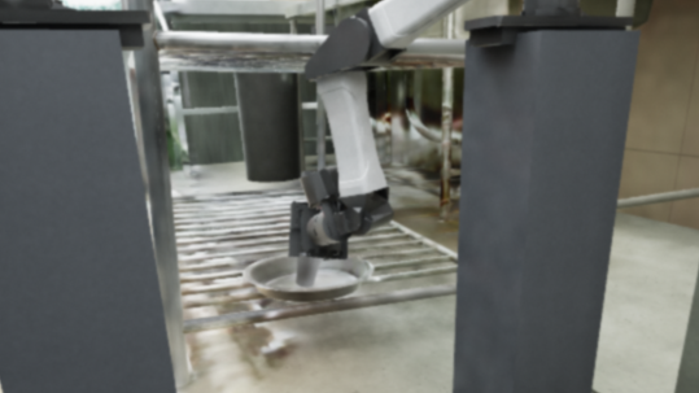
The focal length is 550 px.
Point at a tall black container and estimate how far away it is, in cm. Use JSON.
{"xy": [276, 125], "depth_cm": 283.4}
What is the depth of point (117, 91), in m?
0.442
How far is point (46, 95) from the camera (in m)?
0.424
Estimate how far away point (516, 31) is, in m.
0.609
